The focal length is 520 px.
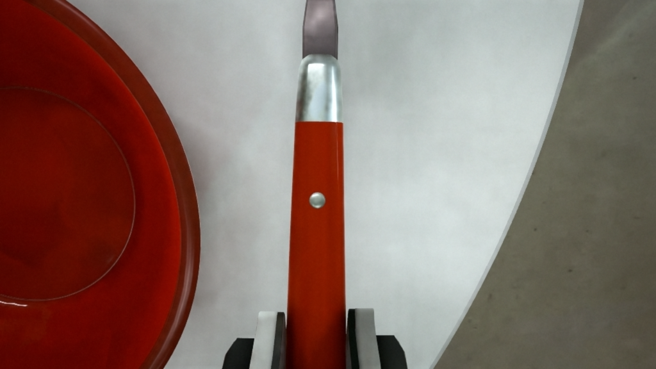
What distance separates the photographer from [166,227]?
19.3 centimetres

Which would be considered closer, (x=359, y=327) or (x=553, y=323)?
(x=359, y=327)

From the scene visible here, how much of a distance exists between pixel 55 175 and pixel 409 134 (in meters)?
0.141

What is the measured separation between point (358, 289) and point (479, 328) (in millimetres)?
867

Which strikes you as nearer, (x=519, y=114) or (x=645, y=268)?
(x=519, y=114)

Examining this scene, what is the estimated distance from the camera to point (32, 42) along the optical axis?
0.181 meters

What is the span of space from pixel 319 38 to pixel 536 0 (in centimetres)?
10.9

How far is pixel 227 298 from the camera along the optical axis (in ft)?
0.721

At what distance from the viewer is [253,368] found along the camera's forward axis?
11.5 centimetres

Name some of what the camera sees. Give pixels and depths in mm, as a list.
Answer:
- red-handled spoon (323, 255): 132 mm

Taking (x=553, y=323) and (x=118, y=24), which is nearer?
(x=118, y=24)

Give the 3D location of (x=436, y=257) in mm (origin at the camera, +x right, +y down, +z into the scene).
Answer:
(46, 31, 218)

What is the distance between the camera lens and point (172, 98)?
0.673ft

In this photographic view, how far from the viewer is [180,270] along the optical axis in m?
0.158

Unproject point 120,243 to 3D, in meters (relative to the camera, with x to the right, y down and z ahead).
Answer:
(-0.084, 0.024, 0.210)

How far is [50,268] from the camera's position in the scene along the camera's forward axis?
0.694ft

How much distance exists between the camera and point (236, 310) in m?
0.221

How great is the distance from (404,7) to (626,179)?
92.0 centimetres
